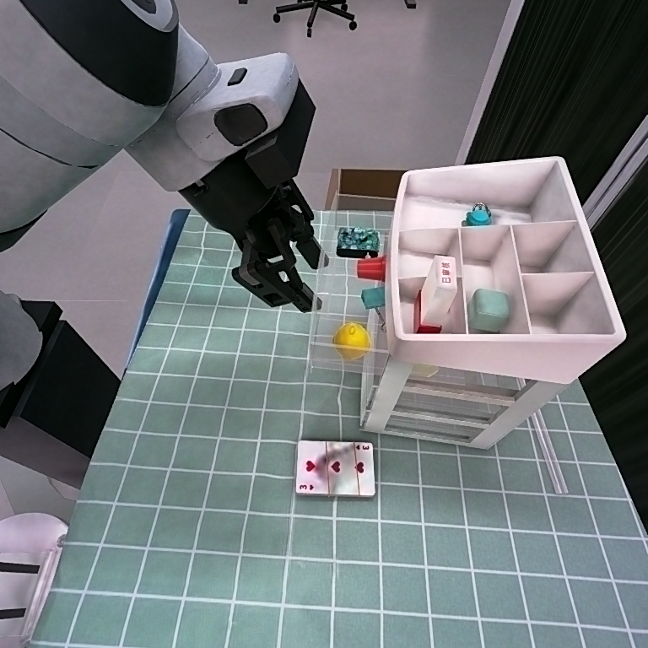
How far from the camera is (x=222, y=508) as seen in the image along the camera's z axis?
1.337 ft

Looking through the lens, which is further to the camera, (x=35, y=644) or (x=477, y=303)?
(x=35, y=644)

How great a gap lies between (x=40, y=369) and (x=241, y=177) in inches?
15.93

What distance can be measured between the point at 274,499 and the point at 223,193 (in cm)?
31.4

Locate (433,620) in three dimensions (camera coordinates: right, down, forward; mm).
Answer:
(102, 278, 363)

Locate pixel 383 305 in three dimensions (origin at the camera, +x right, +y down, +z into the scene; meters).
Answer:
(0.062, -0.019, 0.402)

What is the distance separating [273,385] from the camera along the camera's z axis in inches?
19.29

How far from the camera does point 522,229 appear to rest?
1.106 ft

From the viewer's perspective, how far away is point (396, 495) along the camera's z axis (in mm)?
423

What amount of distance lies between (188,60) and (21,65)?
12.4 cm

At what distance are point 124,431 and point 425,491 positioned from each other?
0.350m

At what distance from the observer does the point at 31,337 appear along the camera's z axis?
0.486 metres

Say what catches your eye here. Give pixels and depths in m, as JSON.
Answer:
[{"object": "teal binder clip", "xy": [372, 301], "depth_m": 0.401}, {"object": "light green cube", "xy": [494, 312], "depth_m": 0.305}, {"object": "teal patterned block", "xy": [360, 244], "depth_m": 0.431}, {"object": "clear plastic rod", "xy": [558, 485], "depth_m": 0.427}]

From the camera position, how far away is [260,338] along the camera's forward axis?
0.528 meters

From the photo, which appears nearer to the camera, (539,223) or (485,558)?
(539,223)

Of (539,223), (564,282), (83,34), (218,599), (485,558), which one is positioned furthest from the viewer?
(485,558)

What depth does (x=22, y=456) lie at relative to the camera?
0.607 metres

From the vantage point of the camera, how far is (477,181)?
40.1 centimetres
